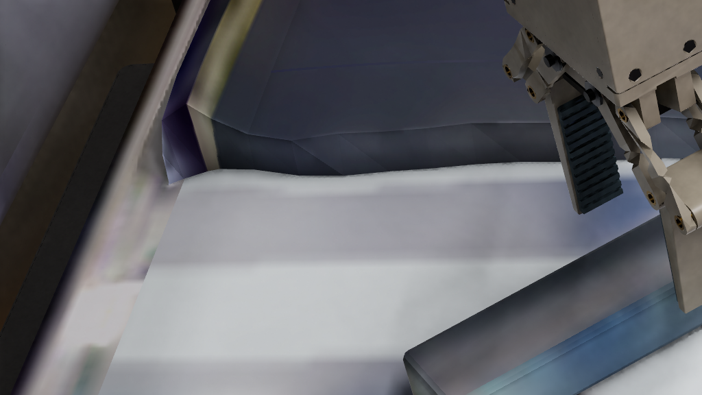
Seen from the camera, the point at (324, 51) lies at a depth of 117.8 cm.
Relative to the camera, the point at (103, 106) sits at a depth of 212.4 cm.
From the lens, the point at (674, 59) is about 90.6 cm away.
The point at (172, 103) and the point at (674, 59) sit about 31.2 cm from each other.
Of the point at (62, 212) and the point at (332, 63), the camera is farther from the point at (62, 212).
